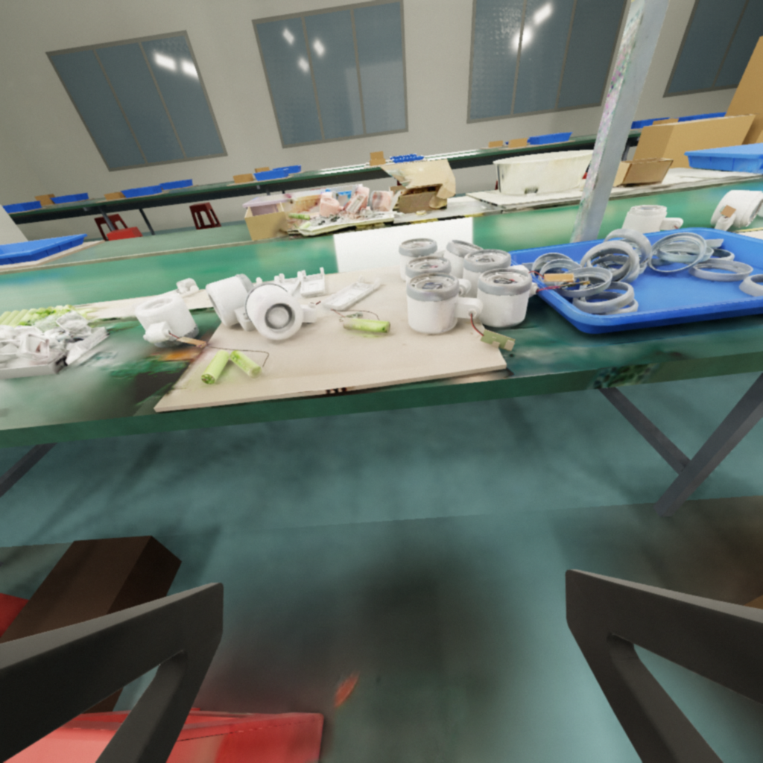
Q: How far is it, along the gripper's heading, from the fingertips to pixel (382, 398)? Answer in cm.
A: 22.0 centimeters.
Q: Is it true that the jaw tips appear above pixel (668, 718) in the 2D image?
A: Yes.
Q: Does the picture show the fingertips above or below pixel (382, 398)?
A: Below.
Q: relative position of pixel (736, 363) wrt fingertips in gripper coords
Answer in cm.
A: Right by 33.6 centimeters, up by 8.2 centimeters, forward by 21.0 centimeters.
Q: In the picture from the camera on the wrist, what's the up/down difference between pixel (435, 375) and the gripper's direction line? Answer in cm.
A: Up by 7.1 centimeters.
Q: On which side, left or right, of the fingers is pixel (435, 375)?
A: Right.
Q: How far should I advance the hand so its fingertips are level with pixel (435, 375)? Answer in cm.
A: 21.3 centimeters.
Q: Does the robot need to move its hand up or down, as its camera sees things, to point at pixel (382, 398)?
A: Up.
